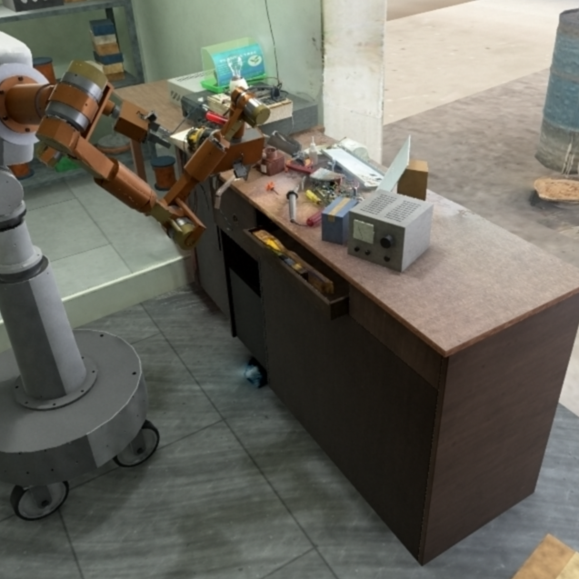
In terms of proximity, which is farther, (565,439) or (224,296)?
(224,296)

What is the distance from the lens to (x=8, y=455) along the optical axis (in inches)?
69.10

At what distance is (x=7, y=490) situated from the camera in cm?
206.3

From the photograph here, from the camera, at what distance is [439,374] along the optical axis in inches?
54.90

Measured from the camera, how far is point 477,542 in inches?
72.34

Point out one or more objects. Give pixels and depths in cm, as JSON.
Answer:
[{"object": "brown water pump", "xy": [273, 167], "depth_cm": 205.4}, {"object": "white metal plate", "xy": [352, 165], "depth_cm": 203.8}, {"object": "cream power board", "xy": [221, 104], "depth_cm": 223.3}, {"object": "thin flat panel", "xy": [398, 167], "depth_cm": 170.0}, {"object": "grey metal bracket", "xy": [275, 139], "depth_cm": 215.2}, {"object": "grey voltage regulator", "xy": [392, 223], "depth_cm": 151.4}]

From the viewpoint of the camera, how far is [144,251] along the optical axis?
297.8cm

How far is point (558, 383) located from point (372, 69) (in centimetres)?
140.4

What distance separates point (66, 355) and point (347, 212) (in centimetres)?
92.1

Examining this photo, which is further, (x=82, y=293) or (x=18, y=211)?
(x=82, y=293)

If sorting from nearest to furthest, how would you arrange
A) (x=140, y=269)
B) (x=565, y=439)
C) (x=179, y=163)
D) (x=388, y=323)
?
1. (x=388, y=323)
2. (x=565, y=439)
3. (x=179, y=163)
4. (x=140, y=269)

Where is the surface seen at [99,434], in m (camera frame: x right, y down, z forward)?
(-0.543, 0.413, 1.822)

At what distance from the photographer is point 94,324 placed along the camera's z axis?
2.771 m

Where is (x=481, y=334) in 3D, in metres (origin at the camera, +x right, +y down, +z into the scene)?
(0.413, 0.098, 1.358)

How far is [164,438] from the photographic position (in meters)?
2.215

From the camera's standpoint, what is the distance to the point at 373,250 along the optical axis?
1586 mm

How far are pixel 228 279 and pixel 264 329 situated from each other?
0.346 meters

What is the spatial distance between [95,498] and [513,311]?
1.408 metres
